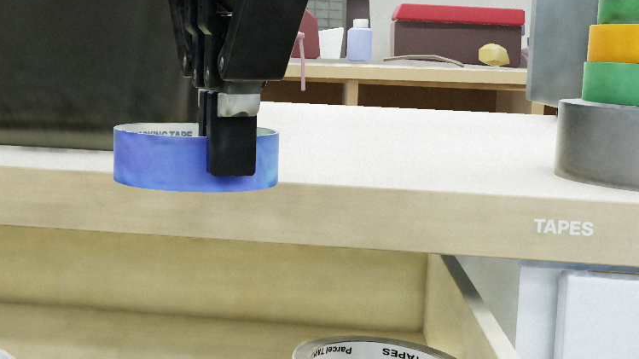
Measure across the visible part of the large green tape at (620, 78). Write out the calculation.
Actual size ≈ 2.5 cm
Edges: (610, 103), (611, 62)
Size in the image = √((611 − 610)² + (103 − 62)²) = 41 px
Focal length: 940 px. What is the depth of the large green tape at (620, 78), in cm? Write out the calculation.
Distance from the camera = focal length × actual size ÷ size in the image = 940 × 2.5 ÷ 41 = 57.3 cm
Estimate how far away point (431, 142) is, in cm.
81.8
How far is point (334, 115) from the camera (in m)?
1.12
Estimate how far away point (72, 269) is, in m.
0.81
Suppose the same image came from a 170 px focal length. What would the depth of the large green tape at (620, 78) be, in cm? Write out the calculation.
Distance from the camera = focal length × actual size ÷ size in the image = 170 × 2.5 ÷ 41 = 10.4 cm
